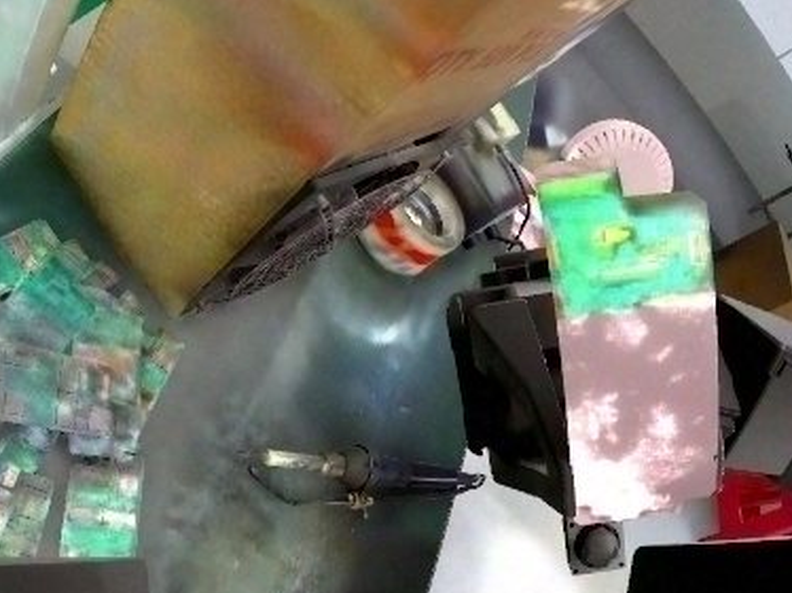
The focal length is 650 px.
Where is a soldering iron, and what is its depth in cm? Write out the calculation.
Pixel: (350, 471)
Endpoints: (347, 505), (358, 444)
Span in the image = √((358 − 347)² + (505 − 444)²) = 62 px
Actual span ≈ 3.8 cm
Depth = focal length × actual span ÷ span in the image = 650 × 3.8 ÷ 62 = 39.8 cm
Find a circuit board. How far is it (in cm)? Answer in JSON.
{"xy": [642, 350], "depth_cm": 13.8}
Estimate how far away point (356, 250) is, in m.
0.489
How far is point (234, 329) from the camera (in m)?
0.398
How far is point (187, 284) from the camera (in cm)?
34.3
